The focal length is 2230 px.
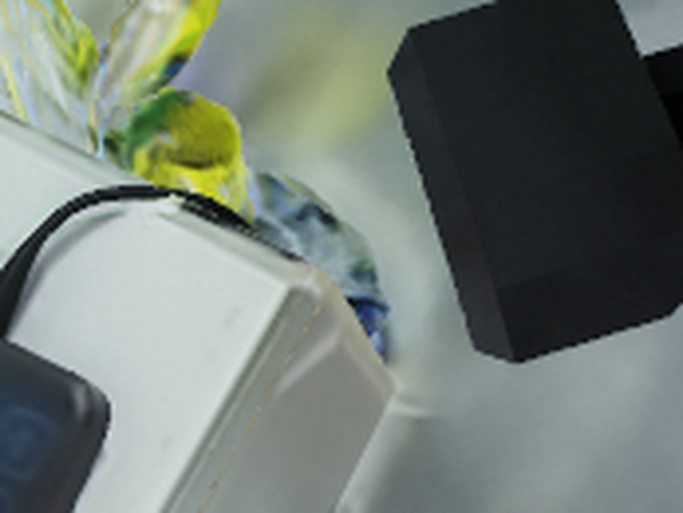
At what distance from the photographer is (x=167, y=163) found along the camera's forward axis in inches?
25.78

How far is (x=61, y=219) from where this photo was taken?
580 mm

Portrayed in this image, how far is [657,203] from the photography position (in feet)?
1.093

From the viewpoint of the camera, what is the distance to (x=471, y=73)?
0.354 meters

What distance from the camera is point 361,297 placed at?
0.657m

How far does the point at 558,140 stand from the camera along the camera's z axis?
0.339 m

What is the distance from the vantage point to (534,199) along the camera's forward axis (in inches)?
13.14

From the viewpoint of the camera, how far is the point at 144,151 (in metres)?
0.657

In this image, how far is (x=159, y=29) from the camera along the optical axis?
2.222 ft
